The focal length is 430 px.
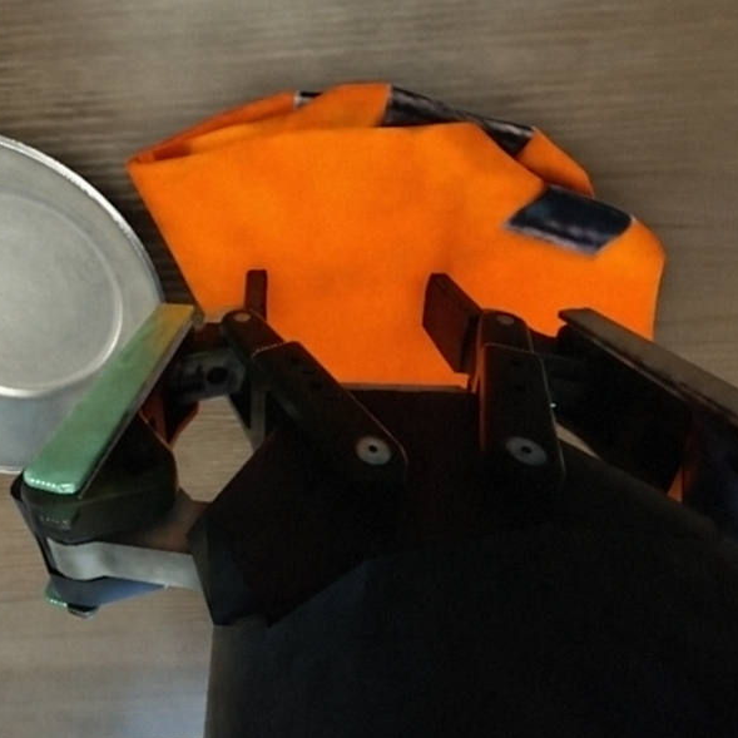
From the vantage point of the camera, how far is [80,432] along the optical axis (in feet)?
0.227

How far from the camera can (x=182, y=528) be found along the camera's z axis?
0.247 ft

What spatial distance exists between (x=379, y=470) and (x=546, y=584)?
3.4cm

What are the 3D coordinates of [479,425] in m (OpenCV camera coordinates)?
(0.019, 0.008, 0.100)

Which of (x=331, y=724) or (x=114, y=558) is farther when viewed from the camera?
(x=114, y=558)

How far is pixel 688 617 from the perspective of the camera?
0.045 metres

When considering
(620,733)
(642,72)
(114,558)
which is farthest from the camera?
(642,72)

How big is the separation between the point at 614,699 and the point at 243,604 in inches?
1.62

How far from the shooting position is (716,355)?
0.237 m

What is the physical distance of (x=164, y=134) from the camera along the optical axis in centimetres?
12.3

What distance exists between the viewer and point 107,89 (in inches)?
4.31

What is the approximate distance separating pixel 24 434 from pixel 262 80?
17.2cm

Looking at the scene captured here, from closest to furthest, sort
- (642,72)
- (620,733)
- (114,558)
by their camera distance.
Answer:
(620,733)
(114,558)
(642,72)

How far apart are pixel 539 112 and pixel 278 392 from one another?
13.9 cm

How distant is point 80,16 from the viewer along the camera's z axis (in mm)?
95

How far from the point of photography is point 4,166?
0.339 feet

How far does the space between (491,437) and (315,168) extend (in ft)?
0.306

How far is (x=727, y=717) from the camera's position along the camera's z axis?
39 millimetres

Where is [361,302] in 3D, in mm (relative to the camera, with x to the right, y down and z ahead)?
(-6, -29, 165)

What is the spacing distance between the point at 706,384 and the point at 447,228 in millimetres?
75

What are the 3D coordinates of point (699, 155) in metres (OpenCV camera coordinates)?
(0.116, -0.084, 0.179)
